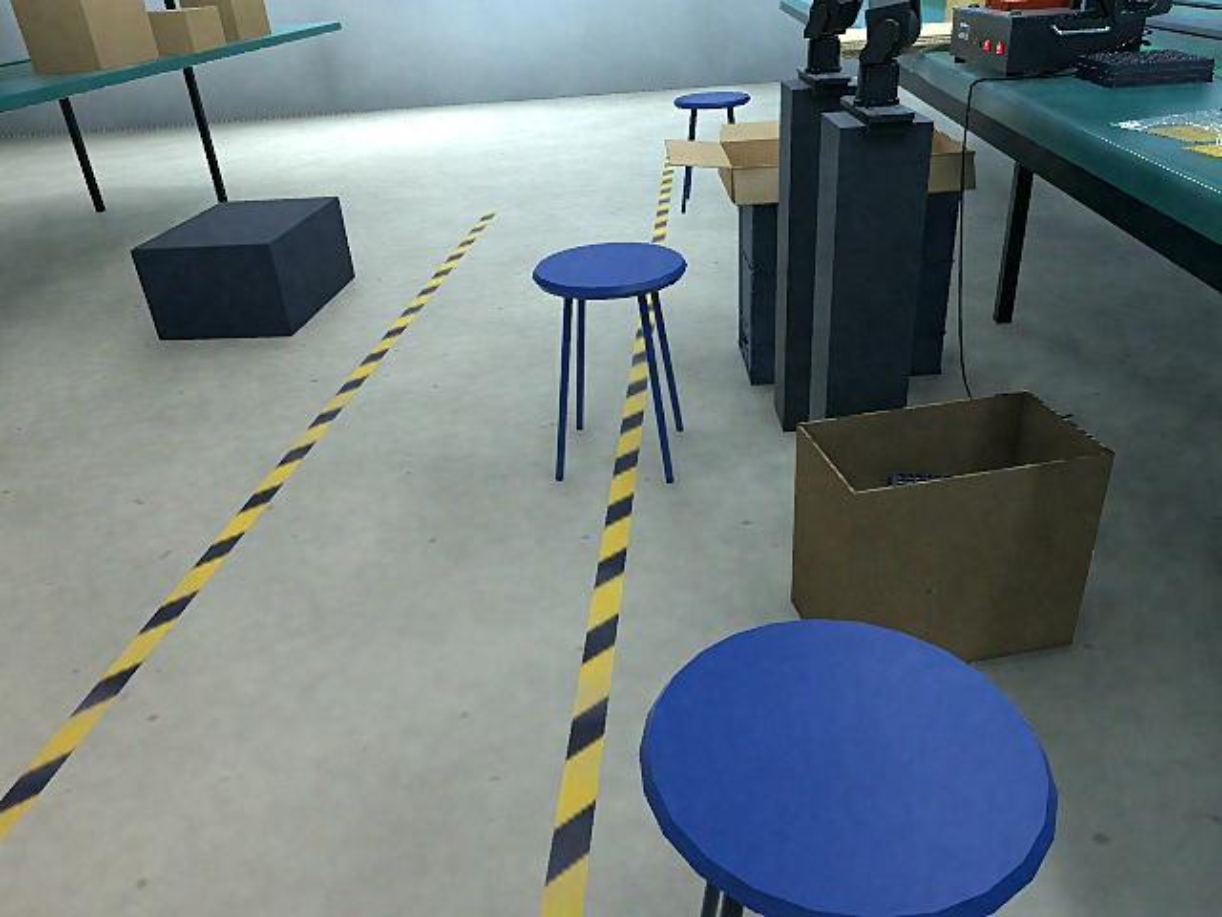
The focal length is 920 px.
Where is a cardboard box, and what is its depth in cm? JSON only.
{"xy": [1014, 459], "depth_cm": 150.6}
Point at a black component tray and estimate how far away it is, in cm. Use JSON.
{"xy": [1171, 60], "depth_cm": 149.3}
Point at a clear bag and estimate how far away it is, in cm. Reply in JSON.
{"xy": [1198, 128], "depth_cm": 112.4}
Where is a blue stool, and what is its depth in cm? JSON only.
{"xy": [554, 272], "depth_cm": 182.9}
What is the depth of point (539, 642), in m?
1.519
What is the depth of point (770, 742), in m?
0.722
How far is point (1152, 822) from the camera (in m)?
1.141
